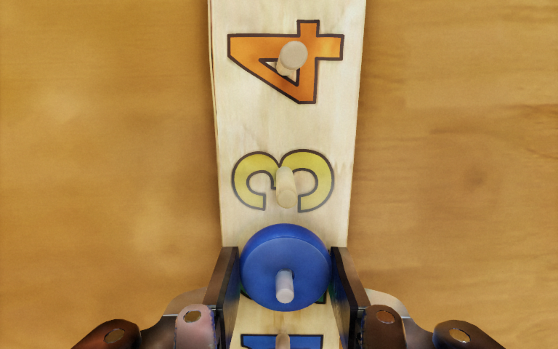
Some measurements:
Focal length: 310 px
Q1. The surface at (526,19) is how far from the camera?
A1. 12.0 cm

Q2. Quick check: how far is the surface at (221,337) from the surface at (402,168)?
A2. 9.8 cm

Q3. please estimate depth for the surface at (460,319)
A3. 16.2 cm

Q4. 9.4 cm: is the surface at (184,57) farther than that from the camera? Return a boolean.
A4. true

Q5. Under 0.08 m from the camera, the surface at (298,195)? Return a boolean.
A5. false

